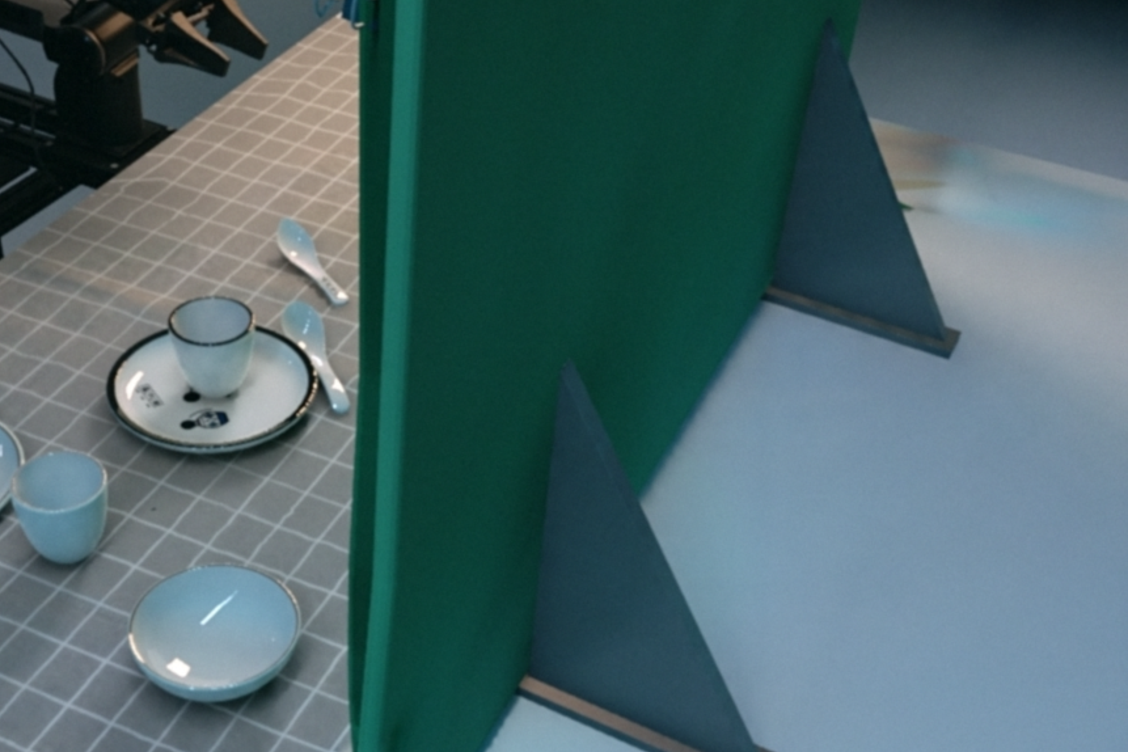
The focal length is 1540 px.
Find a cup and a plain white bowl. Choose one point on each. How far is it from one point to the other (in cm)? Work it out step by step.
Cup: pixel (72, 493), depth ~ 125.4 cm
Plain white bowl: pixel (245, 609), depth ~ 118.7 cm
Difference in the image plane ~ 17.4 cm
Depth difference = 125.4 - 118.7 = 6.7 cm
Total distance = sqrt(difference in the image plane**2 + depth difference**2) = sqrt(17.4**2 + 6.7**2) = 18.6 cm
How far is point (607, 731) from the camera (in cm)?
112.6
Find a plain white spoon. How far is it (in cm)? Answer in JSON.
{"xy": [311, 326], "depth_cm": 148.5}
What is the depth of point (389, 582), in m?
0.816
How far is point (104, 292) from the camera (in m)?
1.532
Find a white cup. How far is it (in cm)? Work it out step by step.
Pixel: (194, 333)
Opposite edges: (210, 296), (210, 396)
Apparent size = 396 - 296 = 100 px
Physical size ~ 9.1 cm
Distance = focal length * physical size / apparent size = 1540 * 9.1 / 100 = 140.1 cm
